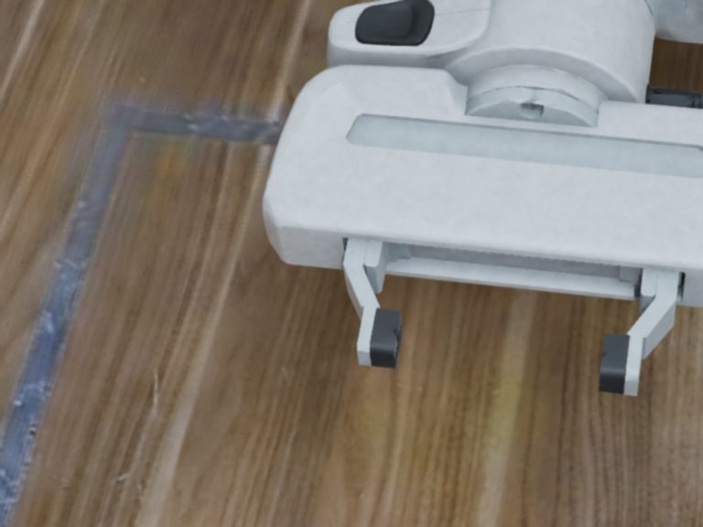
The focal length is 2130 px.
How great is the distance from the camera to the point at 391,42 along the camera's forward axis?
33.58 inches

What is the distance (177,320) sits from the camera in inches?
47.40

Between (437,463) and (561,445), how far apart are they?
0.067 meters

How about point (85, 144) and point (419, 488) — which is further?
point (85, 144)

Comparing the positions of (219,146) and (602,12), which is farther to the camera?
(219,146)

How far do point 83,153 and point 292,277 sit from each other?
0.164 meters

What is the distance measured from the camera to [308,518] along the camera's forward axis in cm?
111.7

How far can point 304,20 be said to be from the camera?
1.348 m

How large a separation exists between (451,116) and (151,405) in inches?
14.87

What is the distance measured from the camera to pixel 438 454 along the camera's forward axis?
1.137 m

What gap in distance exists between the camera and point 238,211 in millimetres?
1252

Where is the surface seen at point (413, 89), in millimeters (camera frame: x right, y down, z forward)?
(25, -70, 849)

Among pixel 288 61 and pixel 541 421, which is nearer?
pixel 541 421

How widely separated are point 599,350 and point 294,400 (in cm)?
17.0

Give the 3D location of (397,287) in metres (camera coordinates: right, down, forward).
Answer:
(0.026, 0.014, 1.209)

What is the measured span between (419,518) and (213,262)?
211 millimetres

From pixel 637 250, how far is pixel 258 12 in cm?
58.8

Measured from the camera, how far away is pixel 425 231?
0.825m

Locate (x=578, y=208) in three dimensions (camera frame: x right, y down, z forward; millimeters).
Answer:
(88, -21, 824)

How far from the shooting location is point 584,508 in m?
1.111

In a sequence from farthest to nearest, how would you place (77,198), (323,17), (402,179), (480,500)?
(323,17), (77,198), (480,500), (402,179)

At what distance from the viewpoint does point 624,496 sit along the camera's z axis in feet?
3.655

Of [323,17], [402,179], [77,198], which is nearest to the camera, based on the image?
[402,179]
